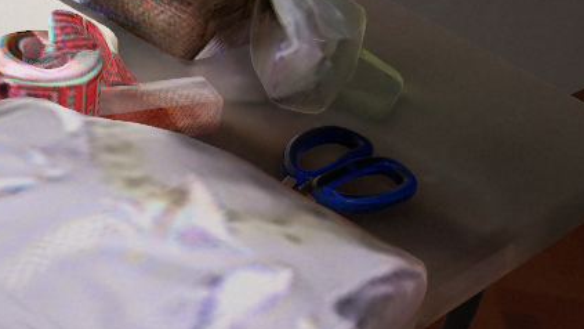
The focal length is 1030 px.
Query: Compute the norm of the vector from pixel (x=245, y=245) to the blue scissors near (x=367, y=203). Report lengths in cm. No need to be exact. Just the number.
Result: 22
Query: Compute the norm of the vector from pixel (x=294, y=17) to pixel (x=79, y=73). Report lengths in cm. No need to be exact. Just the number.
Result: 20
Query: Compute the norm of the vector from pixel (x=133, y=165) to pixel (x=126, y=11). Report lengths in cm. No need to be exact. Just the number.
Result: 34
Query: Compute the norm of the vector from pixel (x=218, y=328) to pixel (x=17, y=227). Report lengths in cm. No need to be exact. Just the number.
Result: 10
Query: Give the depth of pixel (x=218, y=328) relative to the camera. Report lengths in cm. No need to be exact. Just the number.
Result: 41
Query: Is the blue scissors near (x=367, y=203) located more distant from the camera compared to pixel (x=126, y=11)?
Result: No.
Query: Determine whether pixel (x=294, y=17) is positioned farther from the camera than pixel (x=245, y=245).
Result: Yes.
